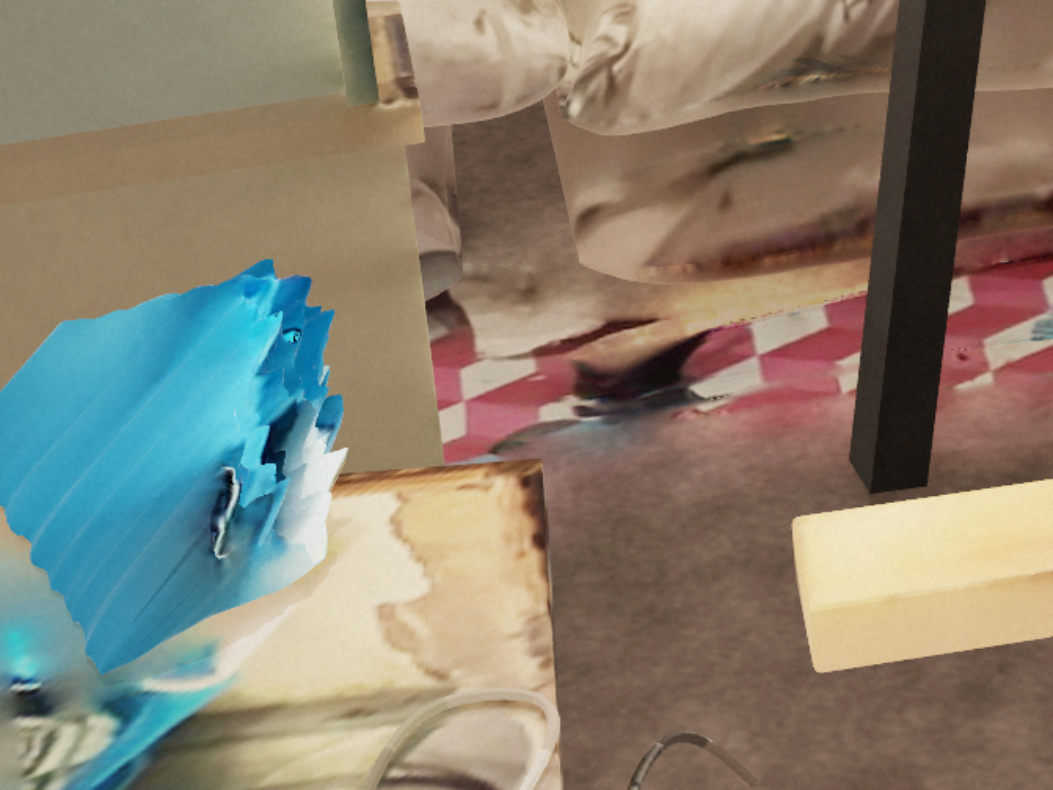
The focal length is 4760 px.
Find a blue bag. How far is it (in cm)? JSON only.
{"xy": [123, 449], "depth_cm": 207.0}
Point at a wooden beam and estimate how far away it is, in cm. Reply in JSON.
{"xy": [983, 556], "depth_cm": 206.7}
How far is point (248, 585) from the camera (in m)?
2.020
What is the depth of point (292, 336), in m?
2.086
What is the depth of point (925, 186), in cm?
313.7
